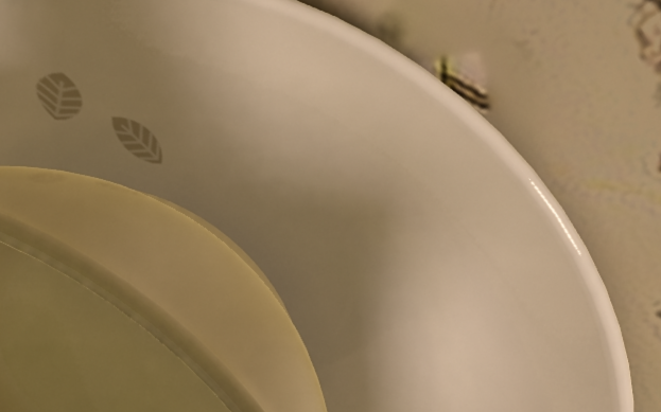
camera range to pixel (190, 332) (centimetres):
7.1
pixel (193, 182) depth (centimetres):
13.7
real distance pixel (280, 94) to pixel (142, 59) (centimetres):
2.5
deeper of pixel (254, 404) and pixel (491, 374):
pixel (491, 374)
depth to pixel (280, 94) (centimetres):
11.7
